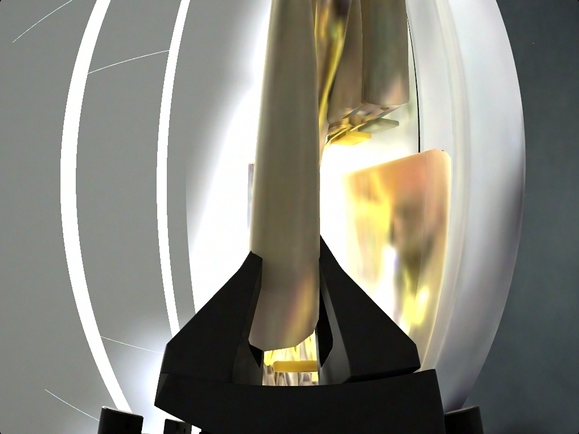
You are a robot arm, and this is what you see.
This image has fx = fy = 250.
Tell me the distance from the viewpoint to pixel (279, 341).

86 millimetres.

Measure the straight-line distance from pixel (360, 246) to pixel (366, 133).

150 millimetres.

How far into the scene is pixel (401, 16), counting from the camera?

185 millimetres.

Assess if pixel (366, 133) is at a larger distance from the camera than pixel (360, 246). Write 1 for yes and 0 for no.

0

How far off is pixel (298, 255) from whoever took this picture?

90 millimetres.

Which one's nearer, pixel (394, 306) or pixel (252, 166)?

Pixel (394, 306).

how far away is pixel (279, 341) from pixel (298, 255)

34 millimetres.

